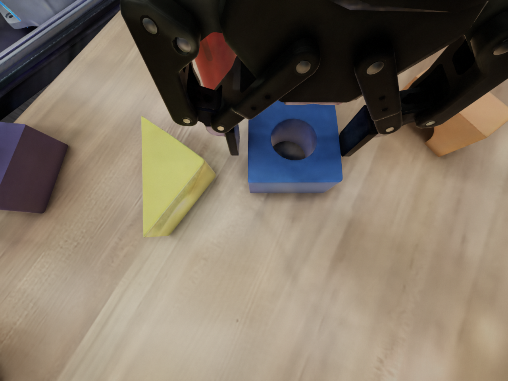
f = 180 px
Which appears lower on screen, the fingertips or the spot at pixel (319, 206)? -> the spot at pixel (319, 206)
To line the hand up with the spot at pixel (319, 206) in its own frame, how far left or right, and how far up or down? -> 3.3 cm right; 4.6 cm down
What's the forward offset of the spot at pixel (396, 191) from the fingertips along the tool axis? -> approximately 1.8 cm
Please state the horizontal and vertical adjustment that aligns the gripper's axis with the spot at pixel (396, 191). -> 10.9 cm right; 3.2 cm down
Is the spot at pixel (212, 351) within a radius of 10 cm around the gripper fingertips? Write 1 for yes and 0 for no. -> 0
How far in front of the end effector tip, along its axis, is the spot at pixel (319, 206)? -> approximately 1.9 cm
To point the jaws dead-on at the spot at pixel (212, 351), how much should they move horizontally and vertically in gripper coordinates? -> 6.5 cm left; 16.6 cm down
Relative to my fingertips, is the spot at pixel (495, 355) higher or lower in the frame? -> lower
